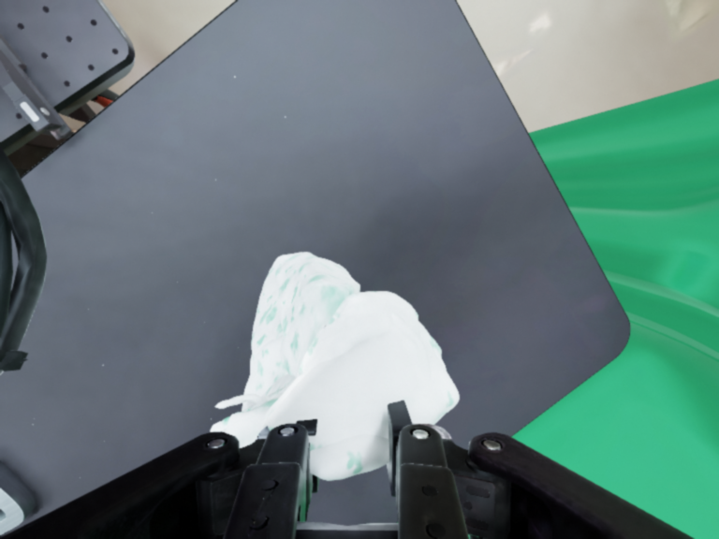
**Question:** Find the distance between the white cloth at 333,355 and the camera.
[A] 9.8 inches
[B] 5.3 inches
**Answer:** B

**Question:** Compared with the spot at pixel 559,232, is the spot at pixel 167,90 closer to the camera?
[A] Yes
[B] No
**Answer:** A

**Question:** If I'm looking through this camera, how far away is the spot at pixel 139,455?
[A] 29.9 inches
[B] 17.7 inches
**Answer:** B

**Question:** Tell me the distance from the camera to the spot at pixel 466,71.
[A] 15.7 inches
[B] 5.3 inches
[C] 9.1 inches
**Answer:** A

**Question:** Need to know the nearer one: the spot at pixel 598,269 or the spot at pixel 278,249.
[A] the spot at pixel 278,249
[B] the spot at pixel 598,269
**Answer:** A

